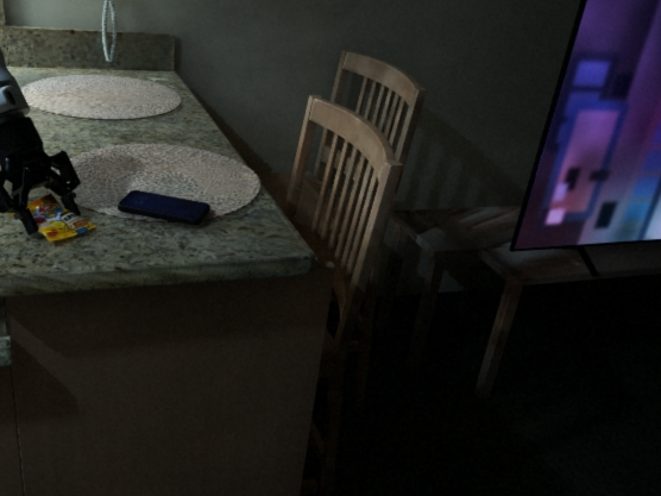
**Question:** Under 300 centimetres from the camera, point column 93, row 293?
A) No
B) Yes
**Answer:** B

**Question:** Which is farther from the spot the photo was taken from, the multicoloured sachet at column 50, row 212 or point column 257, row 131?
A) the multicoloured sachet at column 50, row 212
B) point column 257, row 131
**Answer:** B

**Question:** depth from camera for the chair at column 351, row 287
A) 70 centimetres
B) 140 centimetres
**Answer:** B

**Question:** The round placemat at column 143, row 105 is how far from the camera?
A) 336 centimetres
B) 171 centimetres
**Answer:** B

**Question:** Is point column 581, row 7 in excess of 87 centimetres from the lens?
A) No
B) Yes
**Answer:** B

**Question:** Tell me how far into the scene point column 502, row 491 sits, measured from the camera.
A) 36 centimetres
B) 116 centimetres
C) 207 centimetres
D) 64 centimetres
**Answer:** C

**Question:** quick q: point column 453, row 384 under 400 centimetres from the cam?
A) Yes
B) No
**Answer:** A

